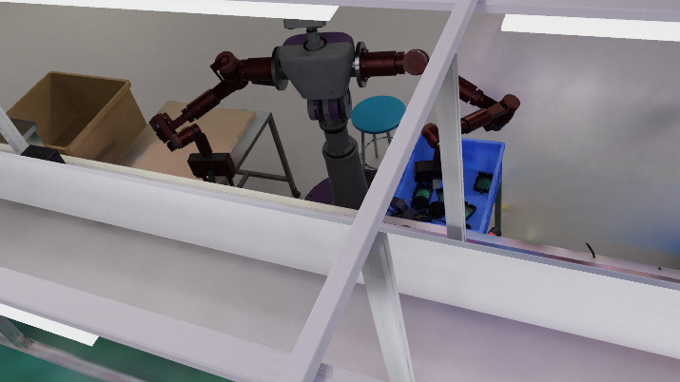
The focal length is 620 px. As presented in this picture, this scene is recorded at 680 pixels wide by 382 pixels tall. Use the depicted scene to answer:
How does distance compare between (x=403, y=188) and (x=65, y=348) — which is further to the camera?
(x=403, y=188)

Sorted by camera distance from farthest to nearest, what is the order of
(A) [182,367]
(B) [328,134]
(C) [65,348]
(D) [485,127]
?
(B) [328,134], (D) [485,127], (C) [65,348], (A) [182,367]

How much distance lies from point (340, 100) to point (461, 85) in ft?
1.544

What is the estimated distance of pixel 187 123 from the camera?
3.155 metres

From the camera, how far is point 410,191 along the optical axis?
2.555m

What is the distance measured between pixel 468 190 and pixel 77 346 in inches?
62.53

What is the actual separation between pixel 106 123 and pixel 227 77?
983 mm

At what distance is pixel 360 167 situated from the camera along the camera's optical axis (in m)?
2.800

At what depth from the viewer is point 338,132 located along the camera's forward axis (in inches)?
103.19

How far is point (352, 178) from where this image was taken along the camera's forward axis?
109.45 inches

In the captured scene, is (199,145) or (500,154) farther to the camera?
(500,154)

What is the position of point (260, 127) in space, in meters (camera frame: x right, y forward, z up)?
(-0.395, 3.072, 0.313)

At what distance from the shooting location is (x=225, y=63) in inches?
95.94

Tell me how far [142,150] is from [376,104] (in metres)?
1.228

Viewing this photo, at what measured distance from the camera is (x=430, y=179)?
2334 millimetres

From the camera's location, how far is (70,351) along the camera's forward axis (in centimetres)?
215.6

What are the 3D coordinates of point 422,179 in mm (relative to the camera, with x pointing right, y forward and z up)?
(308, 2330, 45)

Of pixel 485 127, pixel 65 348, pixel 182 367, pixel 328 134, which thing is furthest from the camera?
pixel 328 134

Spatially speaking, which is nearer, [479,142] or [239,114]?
[479,142]

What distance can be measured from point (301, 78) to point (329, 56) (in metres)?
0.154

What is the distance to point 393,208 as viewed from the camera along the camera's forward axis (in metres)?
2.344

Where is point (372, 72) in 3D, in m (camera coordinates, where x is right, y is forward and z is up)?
(0.122, 2.353, 0.448)

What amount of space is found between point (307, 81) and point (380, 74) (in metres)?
0.281
